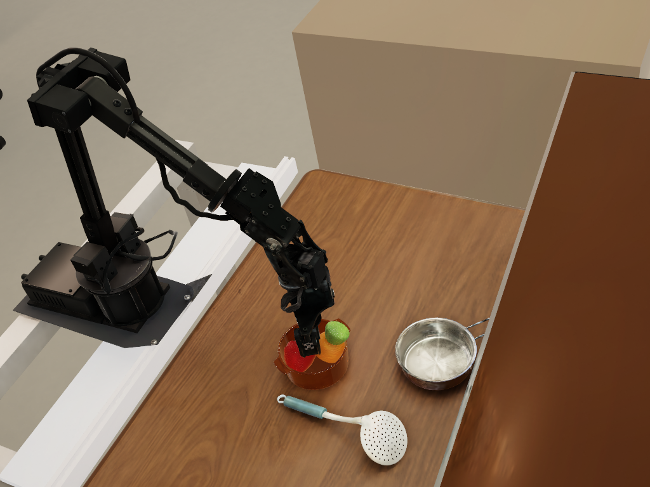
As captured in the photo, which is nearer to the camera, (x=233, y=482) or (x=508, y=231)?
(x=233, y=482)

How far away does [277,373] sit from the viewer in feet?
3.15

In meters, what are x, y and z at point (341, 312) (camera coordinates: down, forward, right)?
(0.092, 1.018, 0.022)

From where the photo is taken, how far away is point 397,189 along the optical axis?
46.41 inches

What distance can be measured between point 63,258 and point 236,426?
37.6 cm

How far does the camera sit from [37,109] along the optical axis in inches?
30.05

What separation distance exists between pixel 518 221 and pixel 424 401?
32.9 centimetres

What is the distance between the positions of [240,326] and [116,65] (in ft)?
1.28

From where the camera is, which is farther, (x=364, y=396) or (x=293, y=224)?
(x=364, y=396)

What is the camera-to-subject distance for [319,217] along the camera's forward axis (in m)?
1.16

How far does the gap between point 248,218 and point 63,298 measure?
0.38 m

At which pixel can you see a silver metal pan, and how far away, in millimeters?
(447, 345), 950 millimeters

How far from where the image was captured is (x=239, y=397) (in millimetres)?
944

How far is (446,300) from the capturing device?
39.56 inches

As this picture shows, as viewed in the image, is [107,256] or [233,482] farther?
[107,256]

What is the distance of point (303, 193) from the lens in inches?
47.55

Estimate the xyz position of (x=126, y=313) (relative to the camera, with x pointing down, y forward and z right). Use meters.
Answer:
(0.093, 1.017, -0.265)

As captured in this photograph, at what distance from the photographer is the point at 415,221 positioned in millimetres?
1121

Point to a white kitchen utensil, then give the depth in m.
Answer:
(298, 403), 0.906 m
